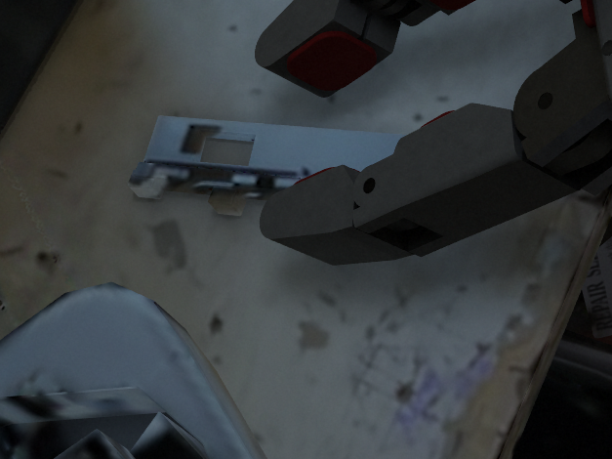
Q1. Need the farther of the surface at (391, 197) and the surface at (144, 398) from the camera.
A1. The surface at (391, 197), it's more distant.

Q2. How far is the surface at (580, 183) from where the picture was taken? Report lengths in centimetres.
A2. About 49.0 cm.

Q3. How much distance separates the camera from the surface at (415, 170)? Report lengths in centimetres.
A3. Somewhere near 50.6 cm.

